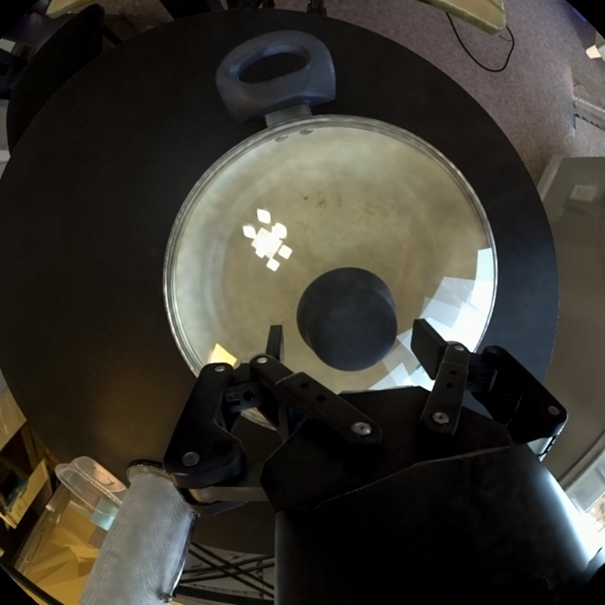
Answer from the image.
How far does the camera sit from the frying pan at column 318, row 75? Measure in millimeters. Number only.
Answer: 140
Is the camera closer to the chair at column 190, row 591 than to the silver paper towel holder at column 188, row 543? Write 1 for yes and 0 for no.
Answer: 0
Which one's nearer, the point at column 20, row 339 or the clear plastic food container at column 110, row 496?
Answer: point at column 20, row 339
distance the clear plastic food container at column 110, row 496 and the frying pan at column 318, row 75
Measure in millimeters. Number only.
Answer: 677
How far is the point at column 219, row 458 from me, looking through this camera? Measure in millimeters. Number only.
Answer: 66
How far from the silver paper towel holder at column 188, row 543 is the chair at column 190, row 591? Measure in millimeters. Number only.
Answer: 887
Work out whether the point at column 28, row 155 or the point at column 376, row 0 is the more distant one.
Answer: point at column 376, row 0
